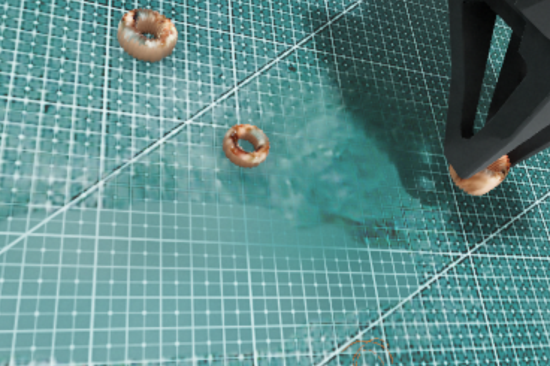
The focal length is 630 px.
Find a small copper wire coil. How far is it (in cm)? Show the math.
Pixel: (262, 142)
Edges: (222, 140), (268, 151)
Apparent span = √((268 − 222)² + (151 − 140)²) = 47 px
Real span ≈ 1.8 cm
Depth = focal length × real span / apparent span = 630 × 1.8 / 47 = 24.1 cm
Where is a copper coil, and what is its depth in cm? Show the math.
Pixel: (144, 18)
Edges: (135, 58), (158, 12)
Apparent span = √((158 − 135)² + (58 − 12)²) = 51 px
Real span ≈ 2.0 cm
Depth = focal length × real span / apparent span = 630 × 2.0 / 51 = 24.7 cm
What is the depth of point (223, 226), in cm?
22.3
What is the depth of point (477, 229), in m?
0.279
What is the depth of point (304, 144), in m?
0.259
